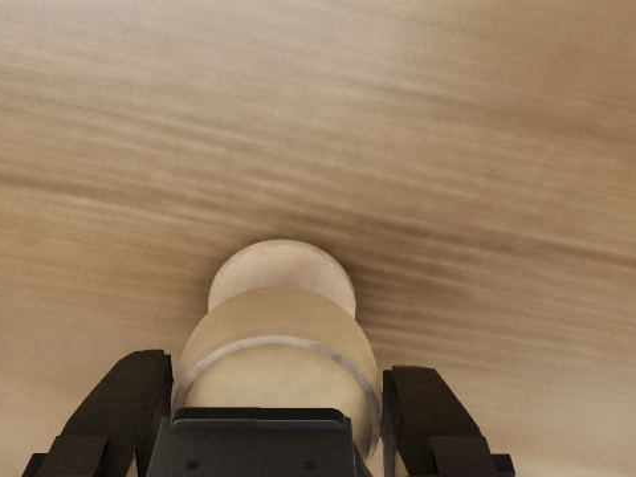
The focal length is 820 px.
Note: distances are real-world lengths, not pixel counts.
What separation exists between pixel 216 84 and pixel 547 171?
9.0 centimetres

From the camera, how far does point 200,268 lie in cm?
22.8

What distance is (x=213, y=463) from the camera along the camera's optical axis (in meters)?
0.11

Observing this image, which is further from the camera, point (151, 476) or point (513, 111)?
point (513, 111)

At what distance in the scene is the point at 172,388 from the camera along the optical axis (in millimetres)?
182

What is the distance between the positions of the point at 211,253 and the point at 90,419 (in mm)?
75

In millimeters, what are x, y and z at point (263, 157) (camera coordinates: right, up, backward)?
(-15, 22, -216)

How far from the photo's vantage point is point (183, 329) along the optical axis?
0.24 metres

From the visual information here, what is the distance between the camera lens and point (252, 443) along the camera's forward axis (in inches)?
4.53

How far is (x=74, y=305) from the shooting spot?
23.2 centimetres

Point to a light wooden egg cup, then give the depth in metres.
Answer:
(323, 305), 0.187 metres

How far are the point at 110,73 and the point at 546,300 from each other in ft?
0.44

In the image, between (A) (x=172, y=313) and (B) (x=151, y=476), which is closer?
(B) (x=151, y=476)

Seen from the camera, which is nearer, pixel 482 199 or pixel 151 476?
pixel 151 476

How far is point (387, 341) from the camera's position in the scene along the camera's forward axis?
0.24 metres

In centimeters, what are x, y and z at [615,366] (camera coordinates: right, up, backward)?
(8.8, -3.8, -24.4)

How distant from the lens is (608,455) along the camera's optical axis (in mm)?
257

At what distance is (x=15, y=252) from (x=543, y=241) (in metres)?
0.15
